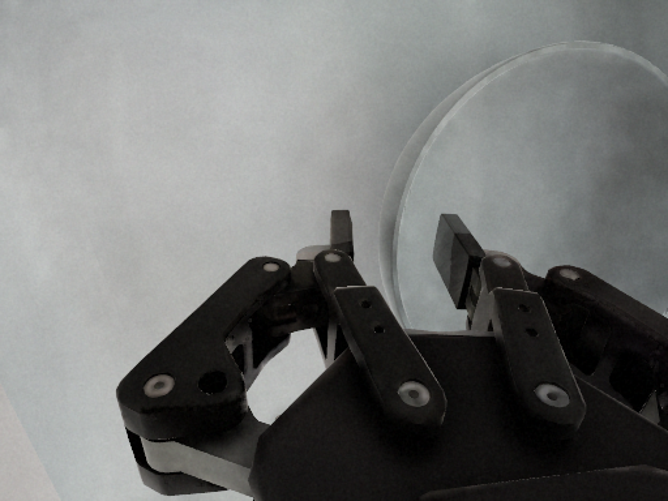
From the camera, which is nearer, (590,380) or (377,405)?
(377,405)

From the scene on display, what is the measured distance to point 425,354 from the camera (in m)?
0.093

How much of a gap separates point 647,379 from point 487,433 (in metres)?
0.063

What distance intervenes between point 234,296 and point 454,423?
0.059m

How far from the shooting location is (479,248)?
0.140 metres

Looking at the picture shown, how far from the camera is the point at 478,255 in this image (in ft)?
0.444

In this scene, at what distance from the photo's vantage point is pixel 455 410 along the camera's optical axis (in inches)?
3.13

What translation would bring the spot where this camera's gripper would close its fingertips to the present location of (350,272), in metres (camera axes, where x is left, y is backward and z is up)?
(0.019, 0.054, -0.013)

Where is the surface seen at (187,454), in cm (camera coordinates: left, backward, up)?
(2.8, -7.8, -3.9)

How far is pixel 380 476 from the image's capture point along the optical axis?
6.7 cm

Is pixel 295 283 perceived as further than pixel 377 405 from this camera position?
Yes

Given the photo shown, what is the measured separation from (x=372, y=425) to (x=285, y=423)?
1.6cm

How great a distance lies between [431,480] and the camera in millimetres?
67

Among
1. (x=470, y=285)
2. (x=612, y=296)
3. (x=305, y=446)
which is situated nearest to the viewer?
(x=305, y=446)

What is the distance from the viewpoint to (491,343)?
0.318 ft

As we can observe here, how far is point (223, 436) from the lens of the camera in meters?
0.079

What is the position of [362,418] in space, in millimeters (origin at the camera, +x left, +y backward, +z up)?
(-5, -77, -31)

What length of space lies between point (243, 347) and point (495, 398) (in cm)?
5.9

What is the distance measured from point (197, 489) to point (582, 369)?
10.7 centimetres

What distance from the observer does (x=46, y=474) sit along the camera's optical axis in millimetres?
134

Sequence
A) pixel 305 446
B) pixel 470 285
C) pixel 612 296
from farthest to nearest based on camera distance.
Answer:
1. pixel 470 285
2. pixel 612 296
3. pixel 305 446

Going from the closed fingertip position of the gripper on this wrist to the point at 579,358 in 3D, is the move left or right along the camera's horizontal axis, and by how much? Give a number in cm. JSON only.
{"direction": "right", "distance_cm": 5.0}

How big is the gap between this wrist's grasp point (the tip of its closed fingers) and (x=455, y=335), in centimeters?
7.8

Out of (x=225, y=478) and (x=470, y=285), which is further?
(x=470, y=285)

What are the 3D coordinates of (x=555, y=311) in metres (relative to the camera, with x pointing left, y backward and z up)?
(-0.065, -0.122, -0.018)

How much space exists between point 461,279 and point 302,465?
0.303 feet
